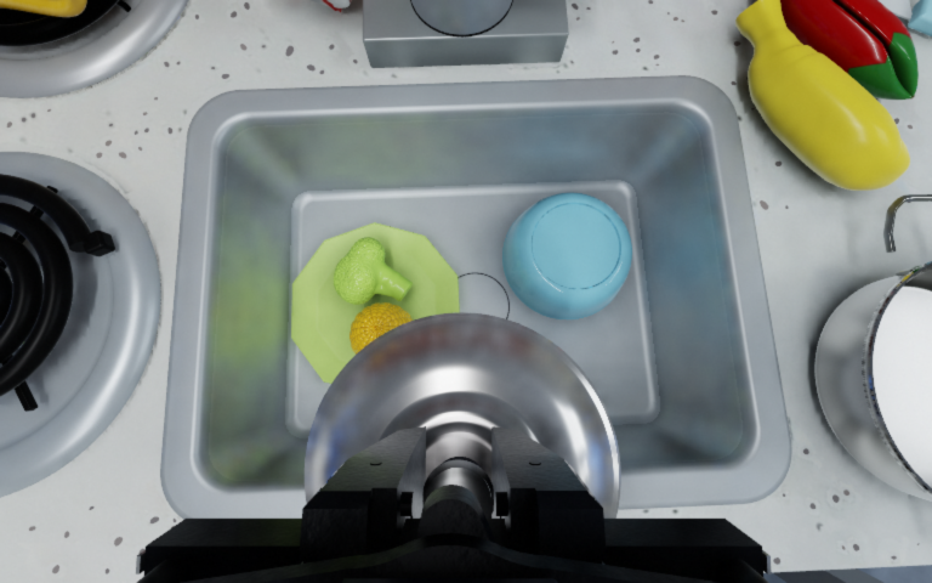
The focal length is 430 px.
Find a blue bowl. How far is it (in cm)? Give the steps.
Pixel: (577, 255)
Endpoints: (502, 256), (632, 256)
Span in pixels = 632 - 502 = 130 px
Actual span ≈ 7.2 cm
Depth = focal length * actual span / span in pixels = 430 * 7.2 / 130 = 23.8 cm
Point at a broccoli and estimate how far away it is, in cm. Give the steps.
Pixel: (354, 286)
Endpoints: (342, 299), (385, 264)
Span in pixels = sqrt((385 - 342)^2 + (299 - 264)^2) = 55 px
Actual span ≈ 3.1 cm
Depth = focal length * actual span / span in pixels = 430 * 3.1 / 55 = 24.2 cm
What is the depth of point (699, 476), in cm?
17.3
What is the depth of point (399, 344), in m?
0.132
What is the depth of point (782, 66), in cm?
18.2
